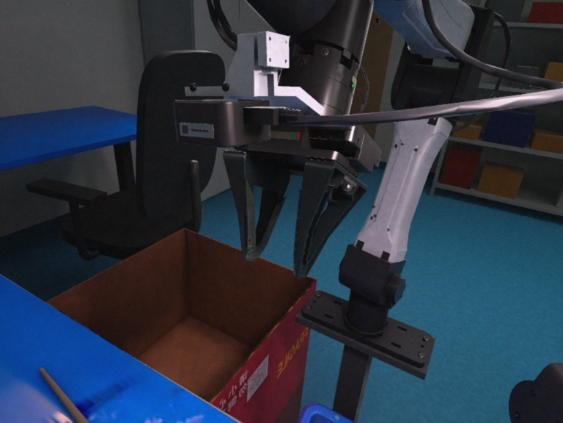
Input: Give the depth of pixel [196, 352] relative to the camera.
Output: roughly 104.9 cm
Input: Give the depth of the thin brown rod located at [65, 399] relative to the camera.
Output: roughly 44.6 cm
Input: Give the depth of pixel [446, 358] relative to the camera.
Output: roughly 151.5 cm
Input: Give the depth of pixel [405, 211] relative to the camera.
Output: roughly 47.1 cm
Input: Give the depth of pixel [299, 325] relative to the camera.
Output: roughly 84.3 cm
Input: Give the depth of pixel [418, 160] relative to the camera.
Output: roughly 45.8 cm
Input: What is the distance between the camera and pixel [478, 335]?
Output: roughly 164.4 cm
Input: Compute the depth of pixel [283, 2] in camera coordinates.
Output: roughly 20.7 cm
